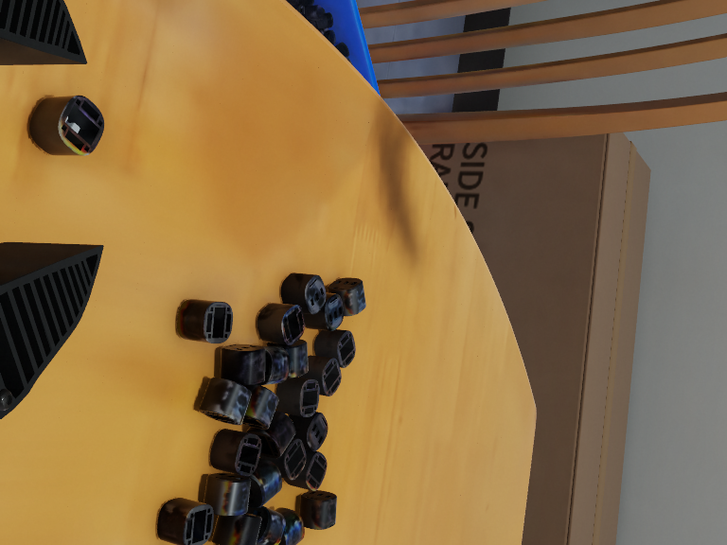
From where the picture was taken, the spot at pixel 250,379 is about 30.4 centimeters away.
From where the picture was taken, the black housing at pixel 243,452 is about 31.7 centimeters away.
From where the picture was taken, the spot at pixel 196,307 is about 28.6 centimeters away.
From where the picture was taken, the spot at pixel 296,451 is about 34.4 centimeters away.
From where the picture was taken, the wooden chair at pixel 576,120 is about 99.7 centimeters away.
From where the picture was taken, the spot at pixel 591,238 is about 154.4 centimeters away.
